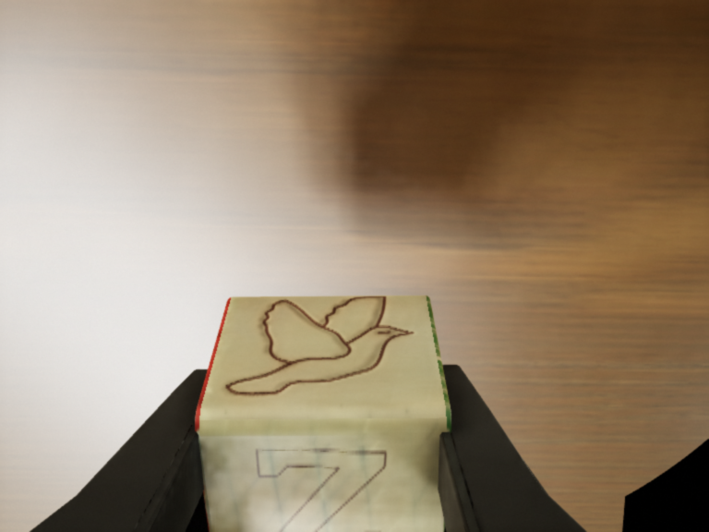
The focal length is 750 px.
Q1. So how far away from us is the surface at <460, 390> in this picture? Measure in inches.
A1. 3.9 inches

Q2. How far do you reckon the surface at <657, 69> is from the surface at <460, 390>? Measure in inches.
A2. 2.9 inches

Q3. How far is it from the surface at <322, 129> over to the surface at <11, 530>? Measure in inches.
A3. 5.2 inches

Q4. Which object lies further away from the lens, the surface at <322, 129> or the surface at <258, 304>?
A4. the surface at <322, 129>

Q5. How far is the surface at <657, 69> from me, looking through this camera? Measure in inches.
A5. 5.3 inches

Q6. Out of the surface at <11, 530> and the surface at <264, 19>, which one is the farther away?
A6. the surface at <11, 530>

